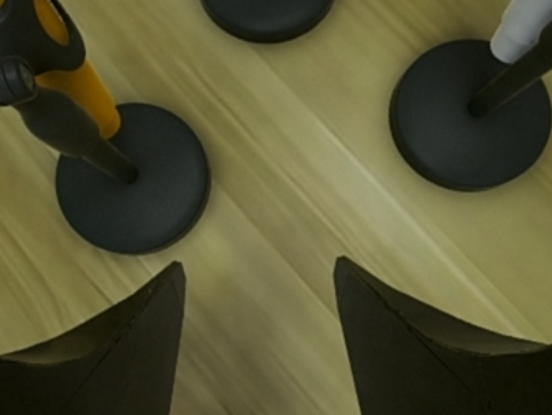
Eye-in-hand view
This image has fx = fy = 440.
Lining my fingers up with the spot at pixel [270, 346] takes a sideways move of 13 mm right.
The approach depth from the fingertips to the spot at pixel [270, 346] is about 49 mm.
